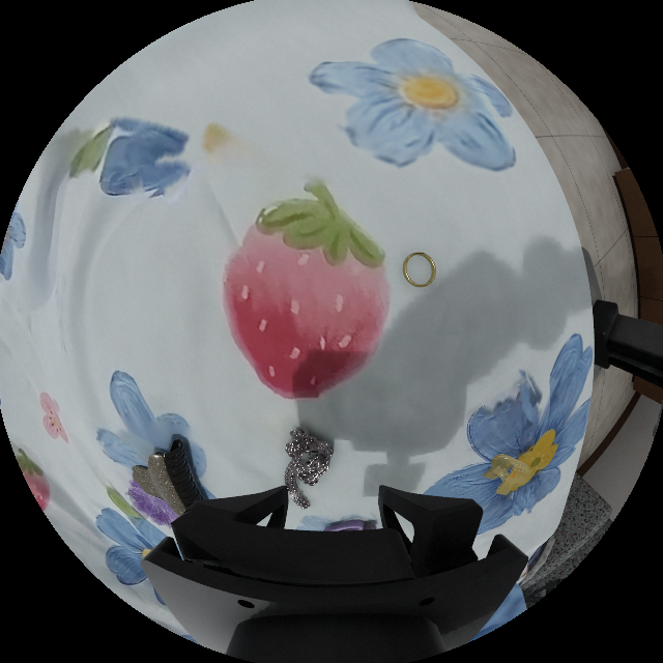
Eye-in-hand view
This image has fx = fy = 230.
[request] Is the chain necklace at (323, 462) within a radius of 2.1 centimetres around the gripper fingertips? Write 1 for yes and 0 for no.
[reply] 0
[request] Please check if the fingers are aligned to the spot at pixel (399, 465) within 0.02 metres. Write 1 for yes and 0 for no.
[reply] 0
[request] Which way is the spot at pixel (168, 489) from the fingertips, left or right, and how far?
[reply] left 14.1 centimetres
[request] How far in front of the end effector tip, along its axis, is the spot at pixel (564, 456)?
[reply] roughly 5.1 centimetres
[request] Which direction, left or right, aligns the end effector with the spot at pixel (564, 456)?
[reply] right
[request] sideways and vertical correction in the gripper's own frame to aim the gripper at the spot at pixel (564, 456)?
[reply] right 30.1 centimetres / down 5.5 centimetres
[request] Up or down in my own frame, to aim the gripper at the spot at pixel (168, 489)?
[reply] down
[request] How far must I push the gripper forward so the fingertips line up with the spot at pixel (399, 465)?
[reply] roughly 3.5 centimetres
